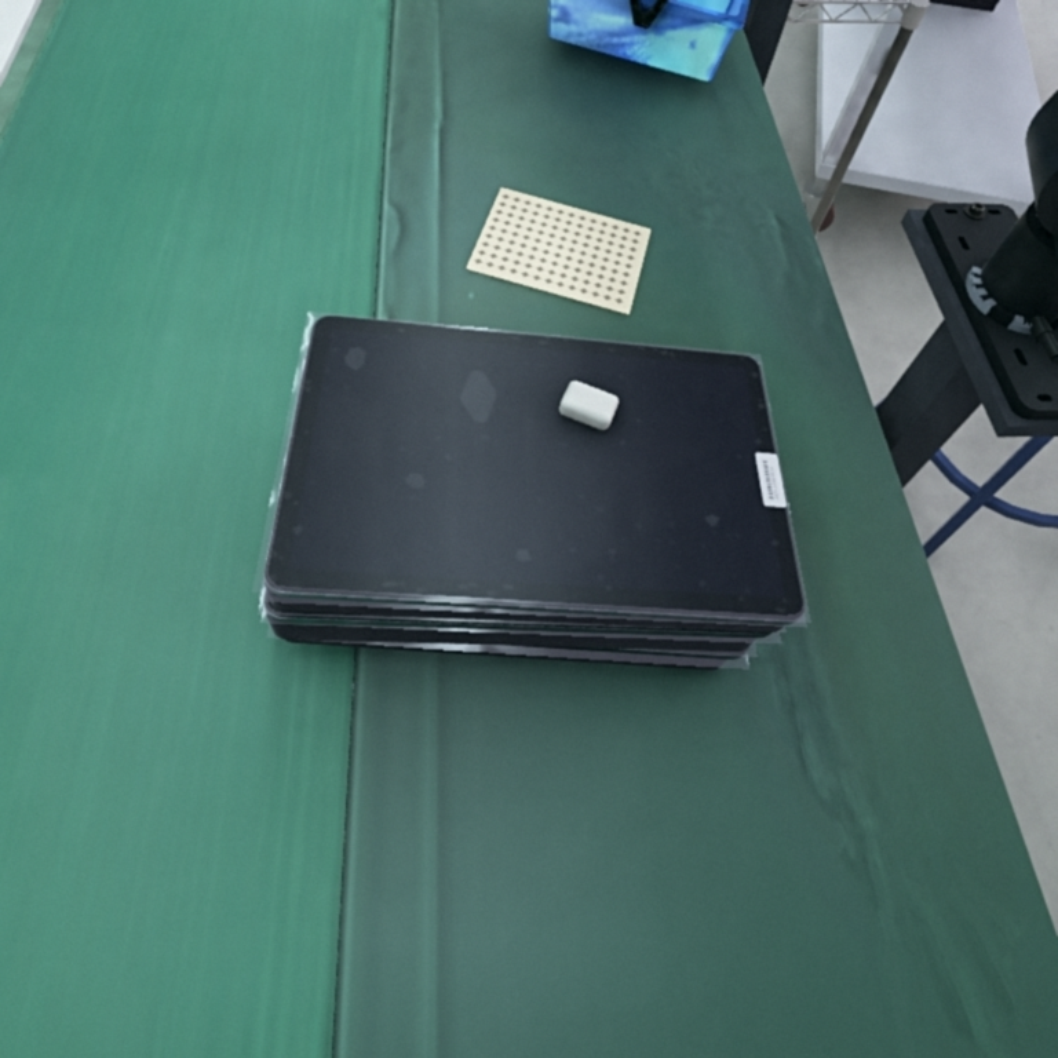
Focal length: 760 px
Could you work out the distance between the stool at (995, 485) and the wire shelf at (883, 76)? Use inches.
25.8 inches
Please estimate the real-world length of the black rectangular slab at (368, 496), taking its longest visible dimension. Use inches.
9.5 inches
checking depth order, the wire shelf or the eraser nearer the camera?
The eraser
